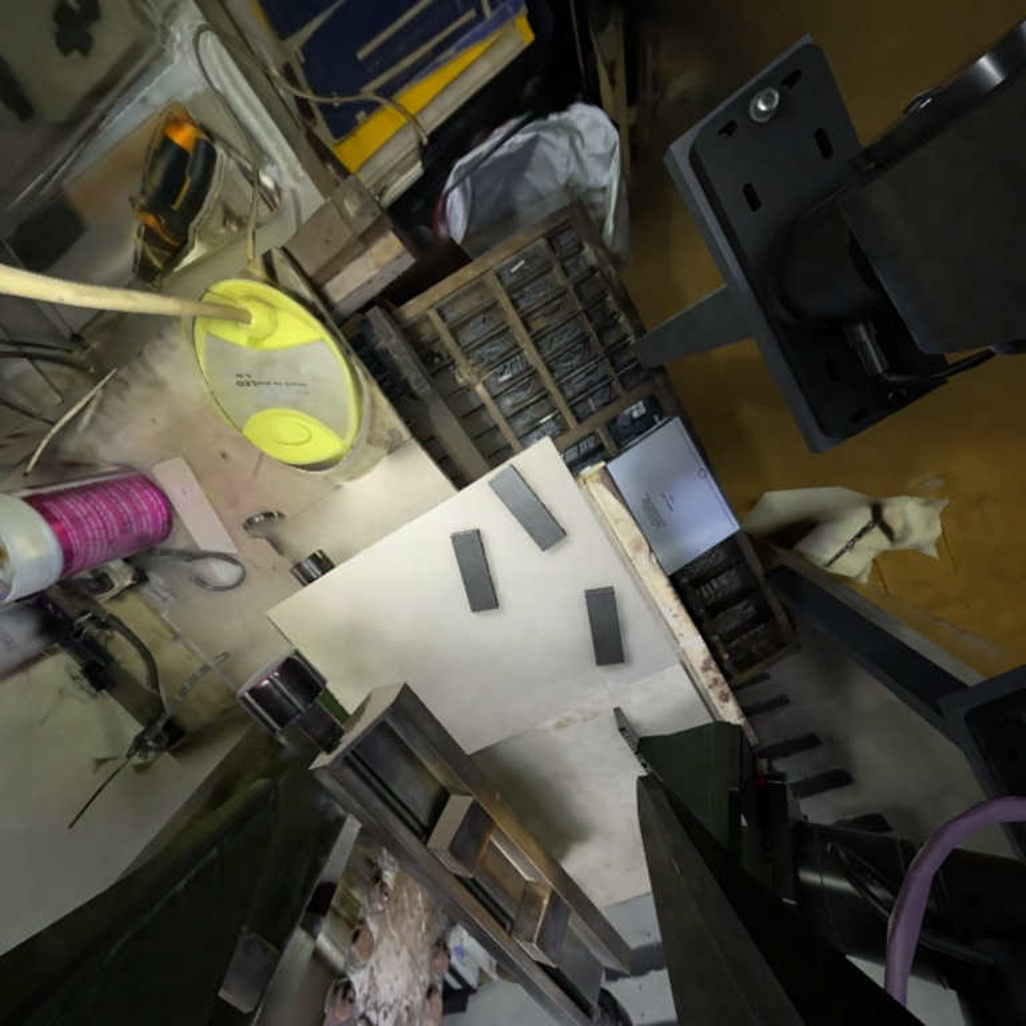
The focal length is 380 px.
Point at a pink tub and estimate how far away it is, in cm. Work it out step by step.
Pixel: (56, 529)
Opposite edges: (60, 479), (90, 569)
Size in pixels = sqrt((90 - 60)**2 + (569 - 479)**2) = 95 px
True size ~ 9.2 cm
Depth = focal length * true size / size in pixels = 380 * 9.2 / 95 = 36.8 cm
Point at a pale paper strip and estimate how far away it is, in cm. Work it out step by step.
Pixel: (179, 470)
Opposite edges: (165, 461), (220, 551)
Size in pixels = sqrt((220 - 165)**2 + (551 - 461)**2) = 105 px
True size ~ 11.6 cm
Depth = focal length * true size / size in pixels = 380 * 11.6 / 105 = 42.0 cm
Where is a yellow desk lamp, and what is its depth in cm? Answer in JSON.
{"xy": [242, 354], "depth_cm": 36.1}
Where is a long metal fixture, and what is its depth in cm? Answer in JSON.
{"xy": [461, 851], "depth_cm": 19.7}
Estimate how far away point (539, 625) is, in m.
0.32
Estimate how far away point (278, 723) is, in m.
0.18
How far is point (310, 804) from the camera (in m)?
0.41
